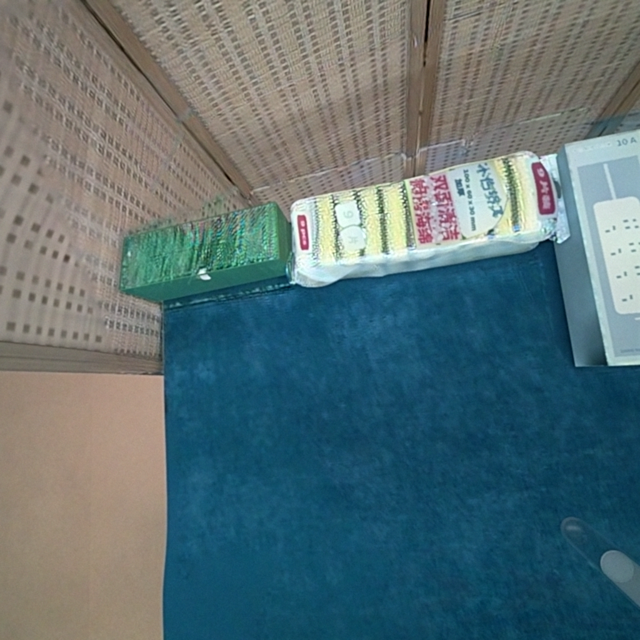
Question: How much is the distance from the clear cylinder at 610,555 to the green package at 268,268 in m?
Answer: 0.425 m

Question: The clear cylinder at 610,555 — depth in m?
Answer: 0.213 m

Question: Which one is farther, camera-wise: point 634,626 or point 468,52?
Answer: point 468,52

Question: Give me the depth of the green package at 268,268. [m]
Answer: 0.469 m

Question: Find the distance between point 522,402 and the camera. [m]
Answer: 0.414 m

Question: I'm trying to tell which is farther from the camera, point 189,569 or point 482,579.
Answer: point 189,569

